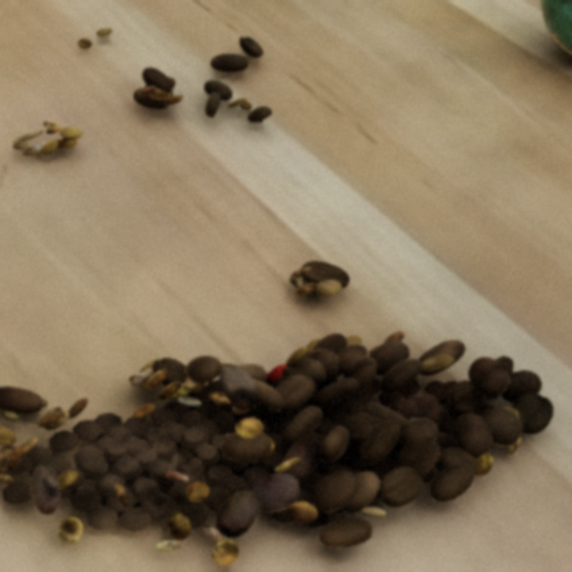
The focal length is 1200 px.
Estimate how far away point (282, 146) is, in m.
0.347
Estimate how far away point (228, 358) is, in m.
0.275
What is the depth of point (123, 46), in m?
0.385
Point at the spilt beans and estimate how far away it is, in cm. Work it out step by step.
Location: (377, 420)
Opposite edges: (374, 402), (422, 486)
Apparent size = √((422 − 374)² + (486 − 402)²) = 97 px
Physical size ≈ 2.1 cm
Depth = focal length × physical size ÷ apparent size = 1200 × 2.1 ÷ 97 = 26.0 cm
